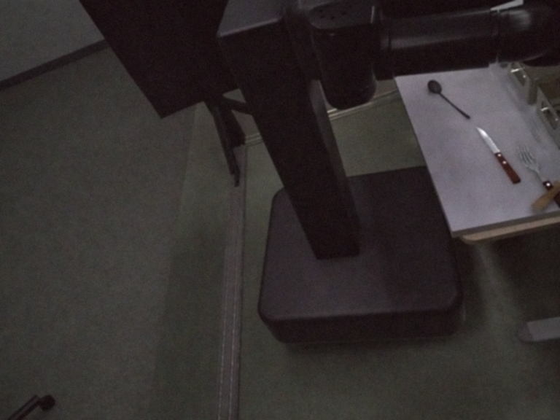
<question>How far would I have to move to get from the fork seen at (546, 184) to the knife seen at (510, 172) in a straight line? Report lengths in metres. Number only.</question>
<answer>0.07</answer>
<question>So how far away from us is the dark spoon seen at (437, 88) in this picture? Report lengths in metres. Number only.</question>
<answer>1.25</answer>
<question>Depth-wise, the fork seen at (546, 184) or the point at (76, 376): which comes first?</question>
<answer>fork seen at (546, 184)</answer>
